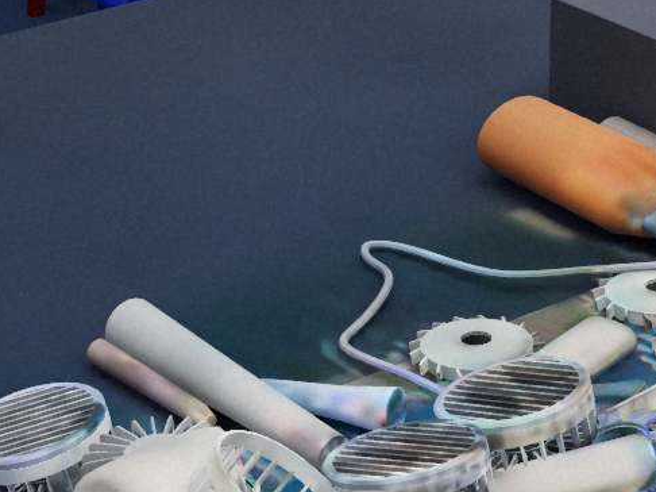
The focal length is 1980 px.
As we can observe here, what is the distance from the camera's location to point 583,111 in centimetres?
107.3

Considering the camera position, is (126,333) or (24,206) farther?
(24,206)

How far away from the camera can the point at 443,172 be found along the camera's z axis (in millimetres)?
1038

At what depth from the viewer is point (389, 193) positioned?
101.7cm

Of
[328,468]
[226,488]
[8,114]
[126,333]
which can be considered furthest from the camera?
[8,114]

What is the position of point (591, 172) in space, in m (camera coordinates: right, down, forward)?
(0.126, -0.035, 0.952)

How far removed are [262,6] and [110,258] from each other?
1.174 ft

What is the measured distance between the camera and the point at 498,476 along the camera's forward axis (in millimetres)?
753

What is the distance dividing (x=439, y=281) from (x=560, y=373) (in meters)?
0.156

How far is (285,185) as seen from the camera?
103.0cm

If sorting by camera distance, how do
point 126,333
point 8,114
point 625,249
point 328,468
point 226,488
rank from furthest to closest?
point 8,114, point 625,249, point 126,333, point 328,468, point 226,488

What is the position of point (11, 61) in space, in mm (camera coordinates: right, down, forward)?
(-193, -112, 1205)

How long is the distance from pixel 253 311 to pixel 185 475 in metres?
0.192

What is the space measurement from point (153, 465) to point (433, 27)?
1.830ft

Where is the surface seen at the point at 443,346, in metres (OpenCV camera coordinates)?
(0.050, 0.043, 0.855)

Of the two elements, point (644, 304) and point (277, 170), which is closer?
point (644, 304)

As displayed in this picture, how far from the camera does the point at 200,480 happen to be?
0.695 m

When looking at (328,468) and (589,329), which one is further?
(589,329)

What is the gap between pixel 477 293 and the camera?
3.009 ft

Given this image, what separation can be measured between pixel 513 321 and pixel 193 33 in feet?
1.374

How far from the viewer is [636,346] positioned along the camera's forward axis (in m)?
0.860

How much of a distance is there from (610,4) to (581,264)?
180 mm

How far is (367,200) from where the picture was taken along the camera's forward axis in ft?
3.316
